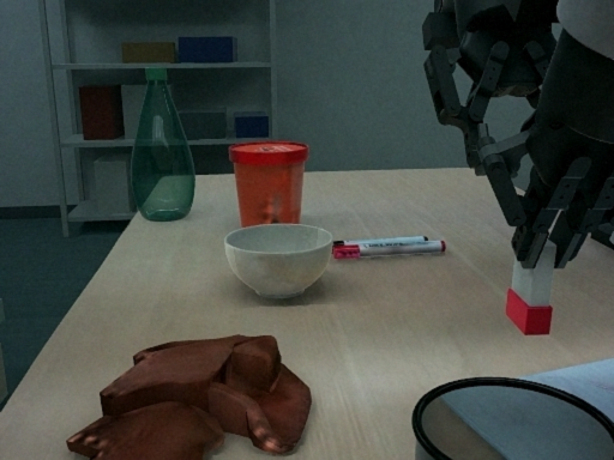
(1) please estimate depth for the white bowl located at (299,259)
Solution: 656 millimetres from the camera.
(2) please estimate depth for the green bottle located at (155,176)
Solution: 982 millimetres from the camera.
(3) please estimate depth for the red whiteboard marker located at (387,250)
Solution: 829 millimetres from the camera.
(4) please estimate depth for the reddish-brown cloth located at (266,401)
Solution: 472 millimetres from the camera.
